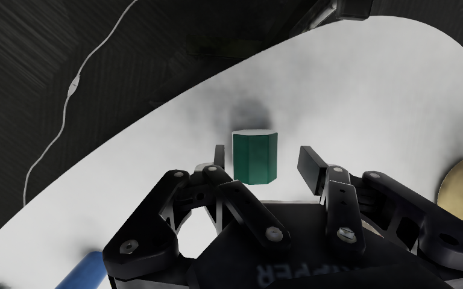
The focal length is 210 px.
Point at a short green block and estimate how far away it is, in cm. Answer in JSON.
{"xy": [258, 152], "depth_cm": 16.1}
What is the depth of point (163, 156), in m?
0.198
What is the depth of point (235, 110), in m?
0.194
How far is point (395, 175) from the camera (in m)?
0.211
